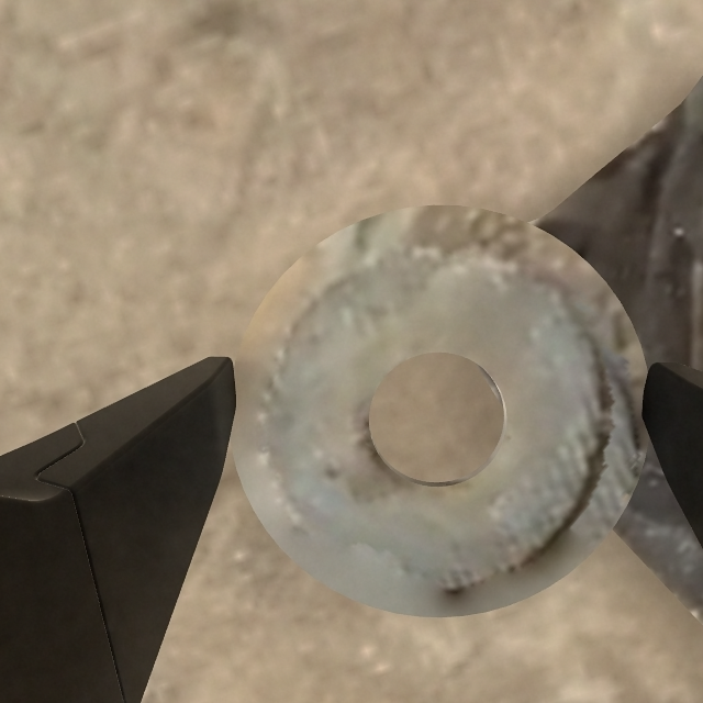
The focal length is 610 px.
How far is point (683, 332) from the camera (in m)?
0.15
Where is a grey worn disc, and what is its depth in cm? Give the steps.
Location: (294, 481)
Endpoints: (439, 205), (439, 617)
Span in the image = 617 - 205 = 412 px
Physical span ≈ 7.7 cm
Distance from the camera = focal length · physical span / span in the image = 610 · 7.7 / 412 = 11.4 cm
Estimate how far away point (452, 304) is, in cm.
11.0
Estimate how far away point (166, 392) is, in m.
0.09
